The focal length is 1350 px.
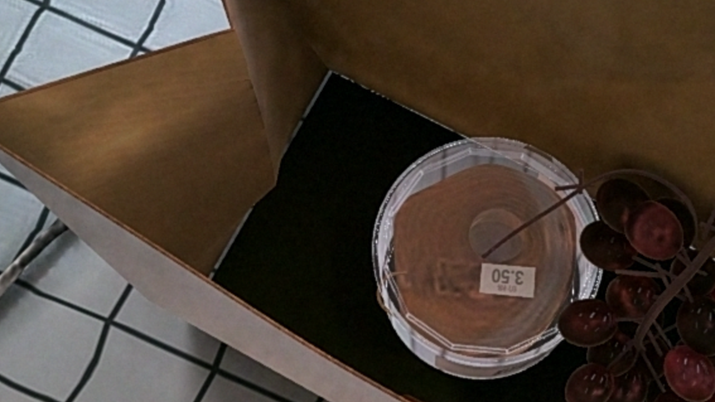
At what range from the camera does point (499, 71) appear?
46.0cm

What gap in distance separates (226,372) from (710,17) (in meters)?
0.286

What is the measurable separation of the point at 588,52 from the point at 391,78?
0.130 m

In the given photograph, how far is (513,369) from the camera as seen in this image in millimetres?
536

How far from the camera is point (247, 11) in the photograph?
0.398 metres

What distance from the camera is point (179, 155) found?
1.335 ft

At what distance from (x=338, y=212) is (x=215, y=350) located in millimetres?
78

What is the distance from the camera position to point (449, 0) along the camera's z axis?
1.376ft

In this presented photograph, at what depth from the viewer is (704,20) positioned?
0.355 metres

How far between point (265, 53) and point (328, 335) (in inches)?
6.49

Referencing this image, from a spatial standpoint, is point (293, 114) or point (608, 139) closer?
point (608, 139)

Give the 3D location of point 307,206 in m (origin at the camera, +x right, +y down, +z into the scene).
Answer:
(-0.021, 0.002, 0.580)

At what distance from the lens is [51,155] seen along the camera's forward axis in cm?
36.0

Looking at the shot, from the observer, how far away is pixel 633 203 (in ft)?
1.531

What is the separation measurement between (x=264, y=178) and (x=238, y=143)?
2.70 inches

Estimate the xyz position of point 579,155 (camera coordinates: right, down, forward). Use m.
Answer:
(0.082, -0.017, 0.497)

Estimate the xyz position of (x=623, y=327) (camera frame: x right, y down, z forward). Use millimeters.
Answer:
(98, 46, 493)

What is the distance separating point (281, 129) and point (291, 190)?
0.248ft

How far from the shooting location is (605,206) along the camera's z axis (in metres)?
0.471
